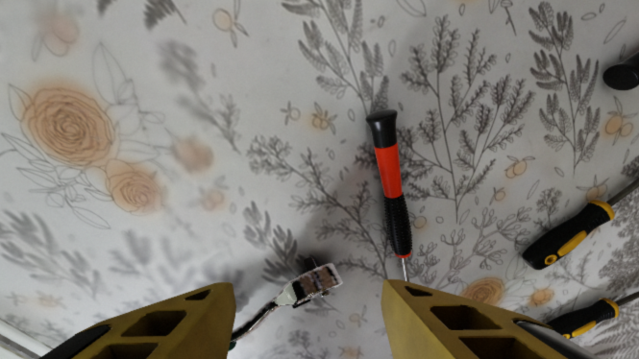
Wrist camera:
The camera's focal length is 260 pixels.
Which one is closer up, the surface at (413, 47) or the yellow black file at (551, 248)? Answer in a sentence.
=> Checking the surface at (413, 47) against the yellow black file at (551, 248), the one with less depth is the surface at (413, 47).
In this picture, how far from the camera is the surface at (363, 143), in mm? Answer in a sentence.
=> The surface at (363, 143) has a depth from the camera of 148 mm.
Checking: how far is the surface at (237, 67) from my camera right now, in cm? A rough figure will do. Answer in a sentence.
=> The camera is separated from the surface at (237, 67) by 12 cm.
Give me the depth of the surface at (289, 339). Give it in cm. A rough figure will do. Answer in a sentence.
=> The camera is separated from the surface at (289, 339) by 19 cm.
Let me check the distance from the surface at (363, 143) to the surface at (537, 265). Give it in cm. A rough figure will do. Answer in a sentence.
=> A straight line from the surface at (363, 143) to the surface at (537, 265) would be 15 cm long.
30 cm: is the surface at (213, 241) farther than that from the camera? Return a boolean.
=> false
